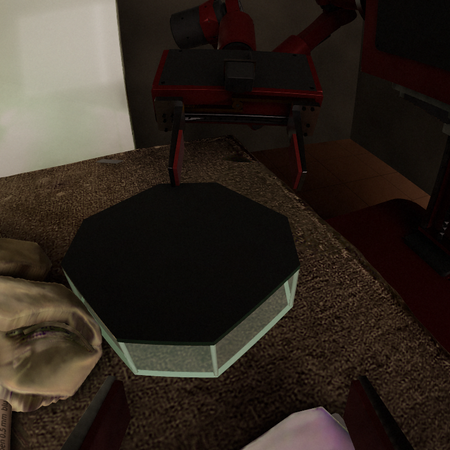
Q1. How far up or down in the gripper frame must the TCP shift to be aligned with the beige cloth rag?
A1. 1.3 cm up

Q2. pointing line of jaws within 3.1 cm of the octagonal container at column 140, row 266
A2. Nope

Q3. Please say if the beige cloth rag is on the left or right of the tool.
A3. Left

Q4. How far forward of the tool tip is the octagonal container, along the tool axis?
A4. 7.6 cm

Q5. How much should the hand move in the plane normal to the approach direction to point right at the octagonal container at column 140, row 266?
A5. 5.7 cm left; 3.4 cm up

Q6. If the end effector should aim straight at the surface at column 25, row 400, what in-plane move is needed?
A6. 11.6 cm left; 3.0 cm down

